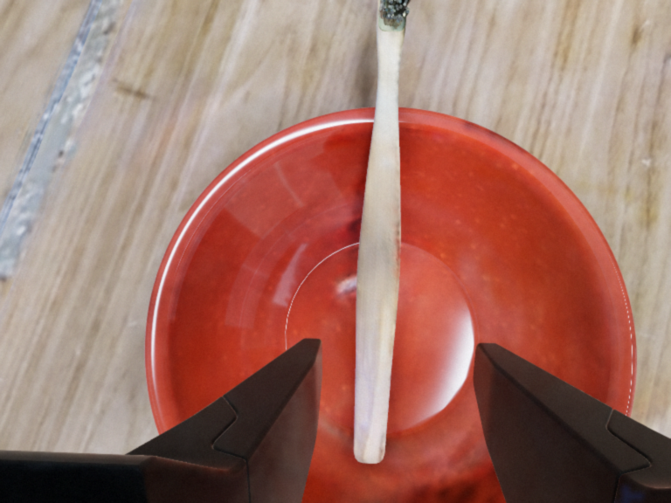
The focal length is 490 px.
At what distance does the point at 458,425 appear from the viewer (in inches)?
7.80

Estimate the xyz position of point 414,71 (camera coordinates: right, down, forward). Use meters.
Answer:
(0.039, -0.089, 0.240)

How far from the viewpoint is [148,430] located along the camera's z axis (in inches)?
8.69

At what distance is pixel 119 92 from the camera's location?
254 millimetres

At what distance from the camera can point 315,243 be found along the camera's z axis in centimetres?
21.7

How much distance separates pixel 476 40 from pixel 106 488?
0.251 meters

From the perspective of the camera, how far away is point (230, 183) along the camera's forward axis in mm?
180

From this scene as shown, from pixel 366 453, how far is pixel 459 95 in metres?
0.168

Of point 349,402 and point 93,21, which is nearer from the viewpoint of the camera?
point 349,402

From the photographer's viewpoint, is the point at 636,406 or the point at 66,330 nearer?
the point at 636,406

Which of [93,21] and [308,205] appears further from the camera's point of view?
[93,21]

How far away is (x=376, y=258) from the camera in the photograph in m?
0.180

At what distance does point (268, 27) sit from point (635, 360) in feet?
0.725

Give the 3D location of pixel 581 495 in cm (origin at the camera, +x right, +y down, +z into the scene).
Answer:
(3.2, 3.2, 6.4)

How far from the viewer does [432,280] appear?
0.214 m

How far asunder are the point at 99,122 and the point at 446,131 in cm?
18.1

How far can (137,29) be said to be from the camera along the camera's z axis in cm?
26.0
